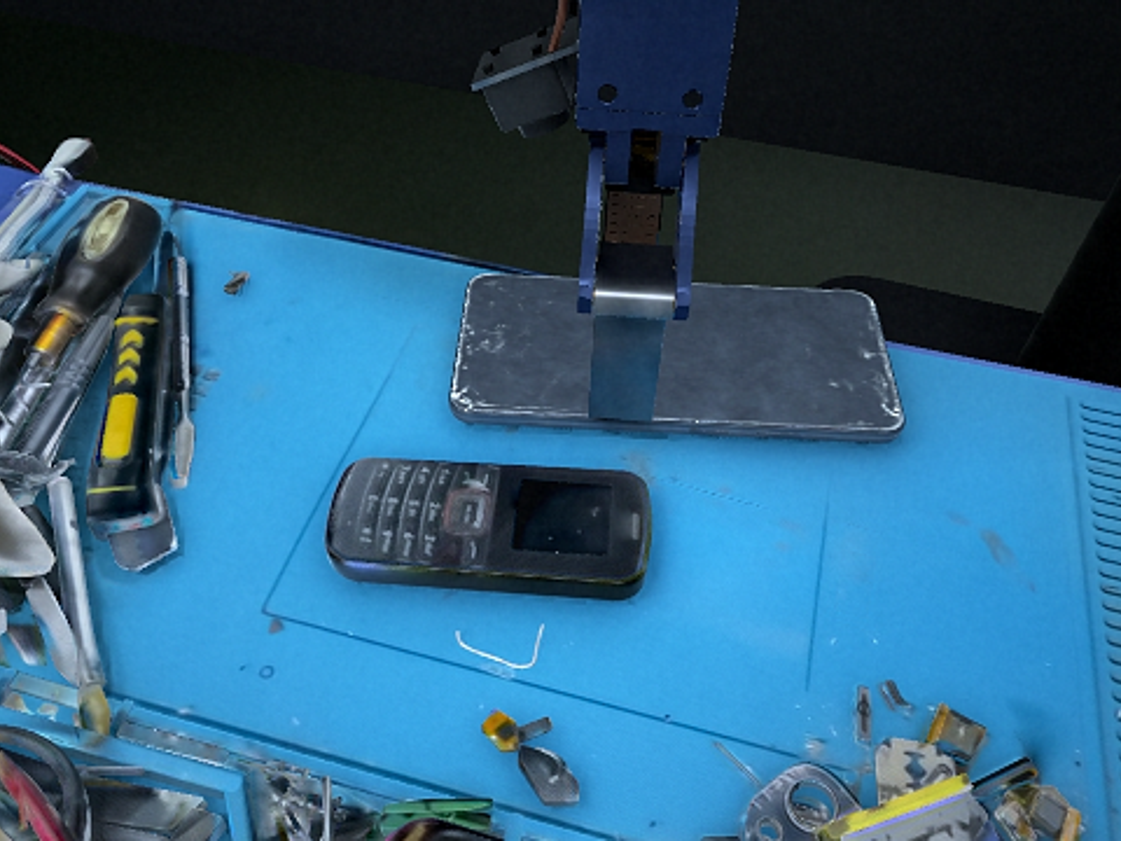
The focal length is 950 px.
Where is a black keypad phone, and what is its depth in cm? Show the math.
Pixel: (608, 543)
Edges: (327, 518), (651, 537)
Apparent size = sqrt((651 - 327)^2 + (537 - 518)^2) = 325 px
Actual size ≈ 10.2 cm
Depth = focal length * actual size / apparent size = 950 * 10.2 / 325 = 29.8 cm
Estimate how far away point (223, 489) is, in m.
0.320
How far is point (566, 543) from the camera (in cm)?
29.4
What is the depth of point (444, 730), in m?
0.268
